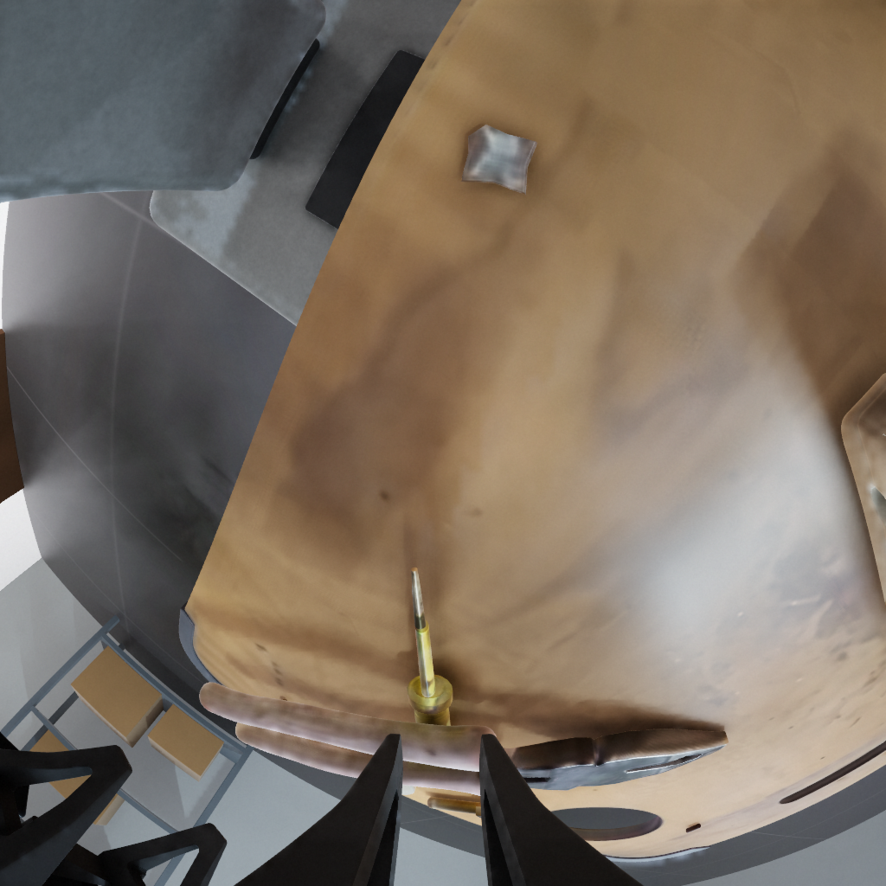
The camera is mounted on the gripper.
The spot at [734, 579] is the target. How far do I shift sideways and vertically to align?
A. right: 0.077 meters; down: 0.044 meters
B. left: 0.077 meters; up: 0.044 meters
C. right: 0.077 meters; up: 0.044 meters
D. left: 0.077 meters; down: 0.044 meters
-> C. right: 0.077 meters; up: 0.044 meters
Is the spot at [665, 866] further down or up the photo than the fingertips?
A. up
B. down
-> B. down
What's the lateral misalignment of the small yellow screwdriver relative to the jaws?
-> Left: 0.001 meters.
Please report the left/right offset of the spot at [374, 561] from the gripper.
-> Left: 0.020 meters.
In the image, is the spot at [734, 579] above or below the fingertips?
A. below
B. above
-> B. above
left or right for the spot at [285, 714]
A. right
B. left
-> B. left
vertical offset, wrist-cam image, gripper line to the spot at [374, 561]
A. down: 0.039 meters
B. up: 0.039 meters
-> B. up: 0.039 meters
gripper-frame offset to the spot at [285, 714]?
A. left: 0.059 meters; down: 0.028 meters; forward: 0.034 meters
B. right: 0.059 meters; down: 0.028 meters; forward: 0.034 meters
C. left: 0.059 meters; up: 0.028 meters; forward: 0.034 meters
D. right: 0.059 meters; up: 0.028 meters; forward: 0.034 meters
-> A. left: 0.059 meters; down: 0.028 meters; forward: 0.034 meters
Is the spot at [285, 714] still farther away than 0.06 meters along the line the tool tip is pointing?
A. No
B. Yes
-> A. No
